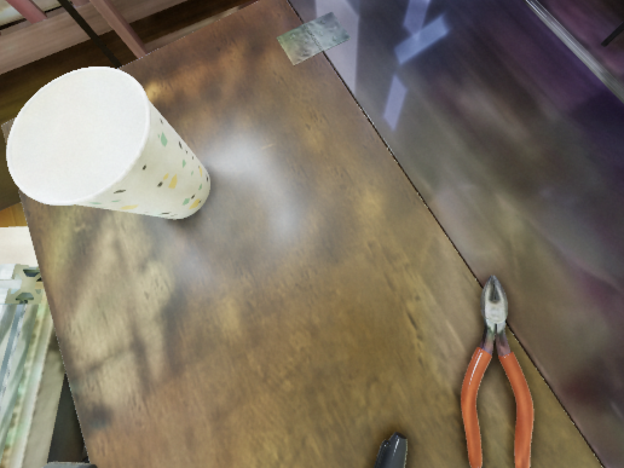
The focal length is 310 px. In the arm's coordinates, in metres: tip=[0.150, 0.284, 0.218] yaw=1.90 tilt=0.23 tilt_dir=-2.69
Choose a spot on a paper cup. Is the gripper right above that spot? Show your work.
Paper cup: at (142, 167)
Going straight down, the gripper lands at: (344, 338)
Gap right in the image ≈ -0.121 m
Gap up in the image ≈ 0.106 m
Image right, in the arm's axes = (cos(yaw), sin(yaw)) = (cos(1.90), sin(1.90)) = (-0.323, 0.946)
Image up, in the arm's axes = (-sin(yaw), cos(yaw)) = (-0.946, -0.323)
Move = gap right × image right + gap up × image up = -0.121 × (-0.323, 0.946) + 0.106 × (-0.946, -0.323) = (-0.061, -0.149) m
Target = tip + move = (0.150, 0.284) + (-0.061, -0.149) = (0.089, 0.135) m
Length of the move = √((-0.061)² + (-0.149)²) = 0.161 m
Lined up (within 0.02 m)? 0.161 ≥ 0.02, so no
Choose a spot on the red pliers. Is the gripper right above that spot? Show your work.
Red pliers: at (473, 376)
Going straight down, the gripper lands at: (344, 338)
Gap right in the image ≈ 0.094 m
Gap up in the image ≈ -0.025 m
Image right, in the arm's axes = (cos(yaw), sin(yaw)) = (cos(1.90), sin(1.90)) = (-0.323, 0.946)
Image up, in the arm's axes = (-sin(yaw), cos(yaw)) = (-0.946, -0.323)
Move = gap right × image right + gap up × image up = 0.094 × (-0.323, 0.946) + (-0.025) × (-0.946, -0.323) = (-0.007, 0.097) m
Target = tip + move = (0.150, 0.284) + (-0.007, 0.097) = (0.143, 0.381) m
Length of the move = √((-0.007)² + 0.097²) = 0.097 m
Lined up (within 0.02 m)? 0.097 ≥ 0.02, so no
